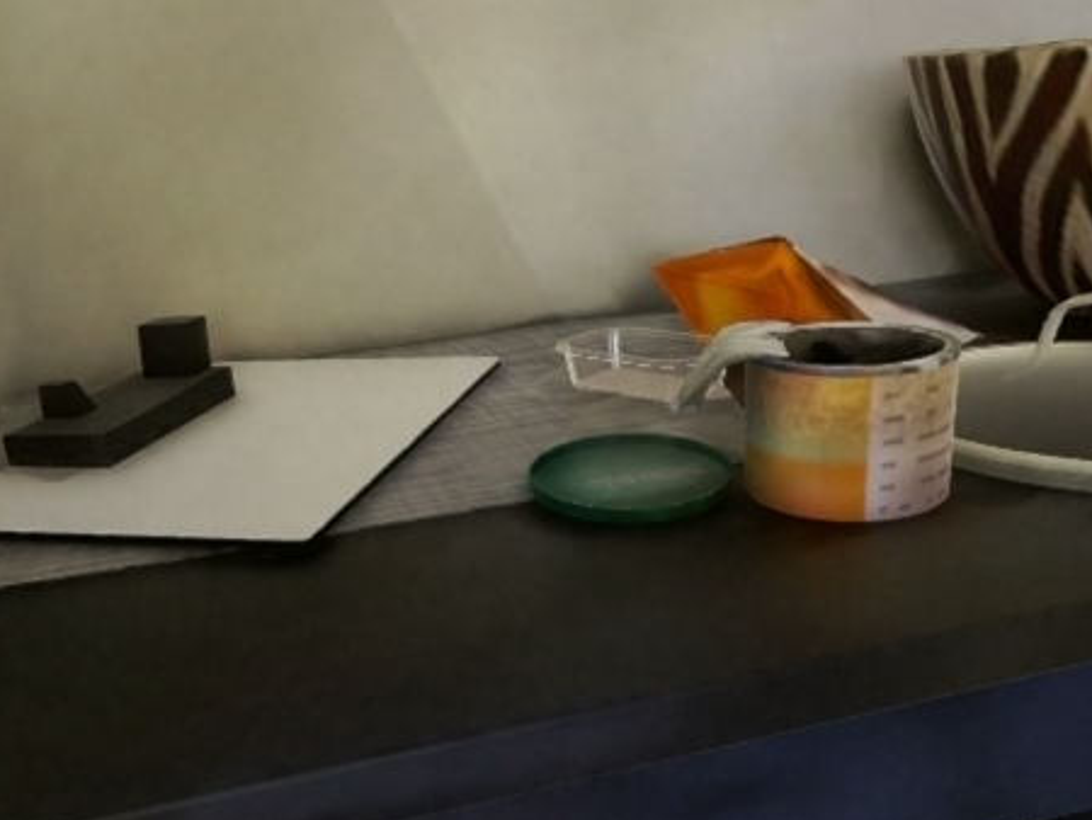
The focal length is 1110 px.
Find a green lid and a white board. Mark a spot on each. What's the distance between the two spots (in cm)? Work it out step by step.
Green lid: at (646, 459), depth ≈ 50.0 cm
White board: at (134, 483), depth ≈ 51.9 cm
Difference in the image plane ≈ 23.7 cm
Depth difference = 51.9 − 50.0 = 1.9 cm
Straight-line distance = √(difference in the image plane² + depth difference²) = √(23.7² + 1.9²) = 23.8 cm
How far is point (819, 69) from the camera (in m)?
0.795
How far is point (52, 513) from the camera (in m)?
0.490
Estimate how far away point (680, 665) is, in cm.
33.6
